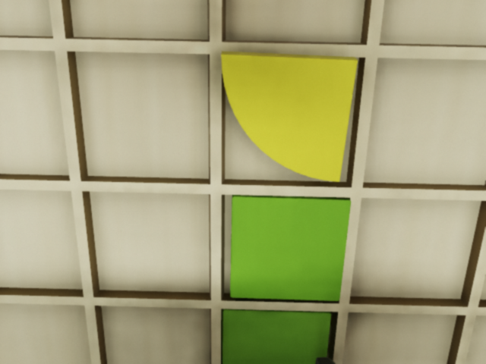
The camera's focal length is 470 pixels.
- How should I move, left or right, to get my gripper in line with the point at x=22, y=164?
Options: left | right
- left
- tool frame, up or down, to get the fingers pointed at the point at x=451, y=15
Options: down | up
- up
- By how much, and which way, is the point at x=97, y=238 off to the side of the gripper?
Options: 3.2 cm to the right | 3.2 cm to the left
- 3.2 cm to the left
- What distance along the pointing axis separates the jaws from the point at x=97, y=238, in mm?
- 9 mm.
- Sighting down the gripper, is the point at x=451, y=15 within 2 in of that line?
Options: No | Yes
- No
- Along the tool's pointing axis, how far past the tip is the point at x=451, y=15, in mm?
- 7 mm.
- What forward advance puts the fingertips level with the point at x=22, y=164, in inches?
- 0.4 in.
